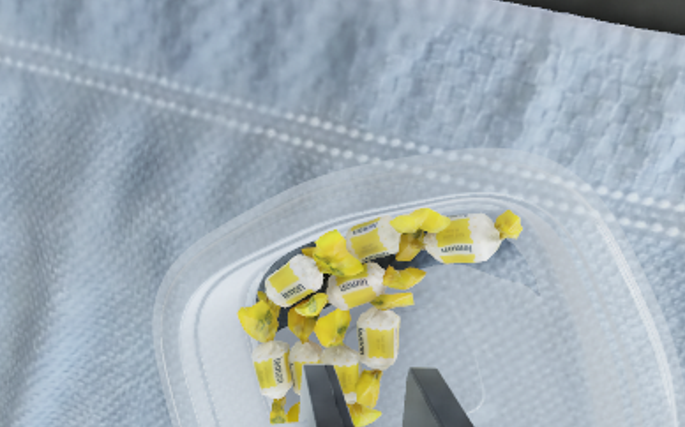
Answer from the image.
### Of point x=13, y=284 and point x=523, y=27, which lies nearer to the camera?
Comparing point x=13, y=284 with point x=523, y=27, the nearer to the camera is point x=523, y=27.

### Using depth, how far is the sweet near x=382, y=344 from the candy near x=285, y=288?
The candy near x=285, y=288 lies at a distance from the sweet near x=382, y=344 of about 4.5cm.

### What distance is the candy near x=285, y=288 from the camera at?
The image puts the candy near x=285, y=288 at a depth of 28.6cm.

### How far is point x=523, y=27 to point x=332, y=131?
Point x=523, y=27 and point x=332, y=131 sit about 7.8cm from each other.

### Distance between point x=13, y=284 and point x=318, y=97 please
As the crow flies, point x=13, y=284 to point x=318, y=97 is 17.2cm.

